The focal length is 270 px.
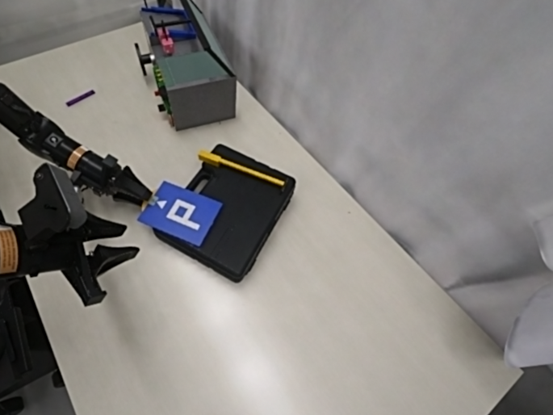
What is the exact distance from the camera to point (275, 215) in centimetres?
57.9

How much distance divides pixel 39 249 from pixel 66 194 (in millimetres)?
67

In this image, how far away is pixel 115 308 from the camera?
47.6 centimetres

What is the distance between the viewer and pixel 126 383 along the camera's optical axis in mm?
419

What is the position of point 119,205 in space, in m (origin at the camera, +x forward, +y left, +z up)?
(0.587, 0.369, 0.004)

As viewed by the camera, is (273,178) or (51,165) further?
(273,178)

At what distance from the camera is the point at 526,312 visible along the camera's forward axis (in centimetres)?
44.4

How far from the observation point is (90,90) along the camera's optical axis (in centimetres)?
74.3

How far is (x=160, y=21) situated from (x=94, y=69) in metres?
0.271

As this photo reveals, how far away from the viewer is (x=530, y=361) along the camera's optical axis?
1.377ft

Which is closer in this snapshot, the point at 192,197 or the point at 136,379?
the point at 136,379

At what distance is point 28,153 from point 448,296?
102.6 cm

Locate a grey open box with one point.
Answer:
(198, 98)

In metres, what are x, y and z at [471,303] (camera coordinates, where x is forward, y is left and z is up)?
(0.584, -0.370, -0.194)

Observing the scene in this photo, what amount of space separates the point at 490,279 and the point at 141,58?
3.058 ft

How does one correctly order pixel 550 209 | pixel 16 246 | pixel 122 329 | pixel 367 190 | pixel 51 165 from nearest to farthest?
pixel 16 246, pixel 51 165, pixel 550 209, pixel 122 329, pixel 367 190

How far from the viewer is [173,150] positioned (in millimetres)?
691

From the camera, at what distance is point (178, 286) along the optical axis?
520 mm

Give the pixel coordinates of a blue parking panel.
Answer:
(189, 213)
